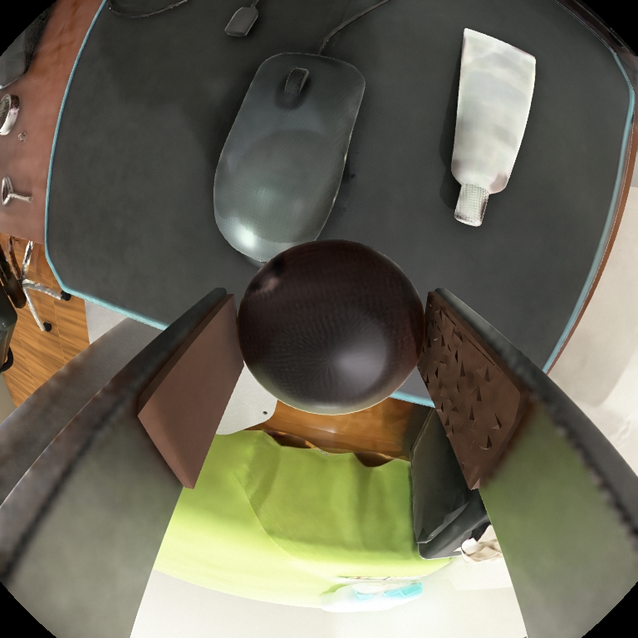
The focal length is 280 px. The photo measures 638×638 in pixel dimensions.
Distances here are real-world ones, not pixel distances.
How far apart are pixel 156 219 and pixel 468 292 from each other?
20.2 cm

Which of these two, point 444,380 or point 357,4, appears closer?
point 444,380

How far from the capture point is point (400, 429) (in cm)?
118.4

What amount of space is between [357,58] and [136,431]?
0.184 metres

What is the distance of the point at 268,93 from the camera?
0.101 meters

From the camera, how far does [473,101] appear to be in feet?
0.333

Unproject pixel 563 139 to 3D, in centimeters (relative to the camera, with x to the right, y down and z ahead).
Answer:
(16.1, -11.8, 11.0)

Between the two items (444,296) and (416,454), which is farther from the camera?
(416,454)

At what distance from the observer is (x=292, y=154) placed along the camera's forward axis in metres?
0.108

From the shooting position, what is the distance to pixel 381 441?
1.220 m

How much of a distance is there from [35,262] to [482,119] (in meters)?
1.748

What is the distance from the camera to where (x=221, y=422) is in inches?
27.98

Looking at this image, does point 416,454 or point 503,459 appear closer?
point 503,459

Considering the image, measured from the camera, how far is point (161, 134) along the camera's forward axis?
0.433 feet

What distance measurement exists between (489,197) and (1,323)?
1.235 metres

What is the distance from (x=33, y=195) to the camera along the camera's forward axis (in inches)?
5.77

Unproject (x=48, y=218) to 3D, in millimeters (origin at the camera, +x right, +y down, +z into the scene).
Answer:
(-230, -85, 153)
